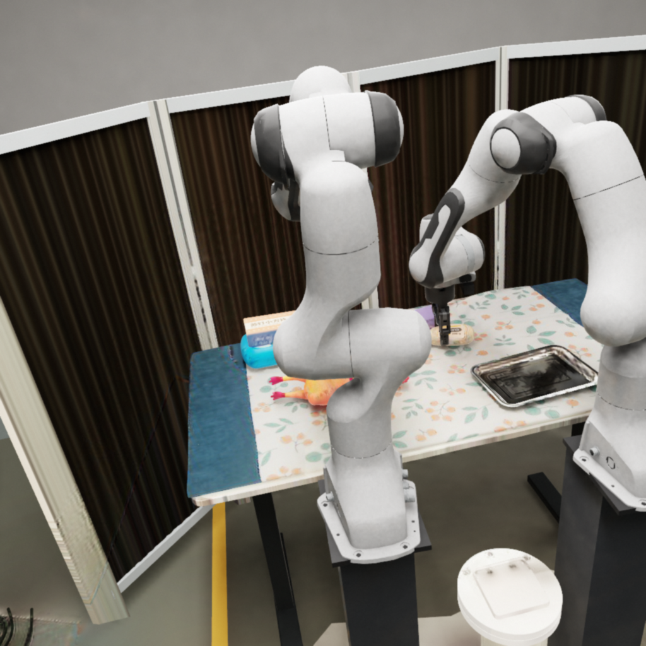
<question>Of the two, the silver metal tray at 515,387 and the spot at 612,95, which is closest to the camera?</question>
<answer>silver metal tray at 515,387</answer>
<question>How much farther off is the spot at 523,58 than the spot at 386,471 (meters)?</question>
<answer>0.78</answer>
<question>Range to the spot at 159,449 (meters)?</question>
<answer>1.83</answer>
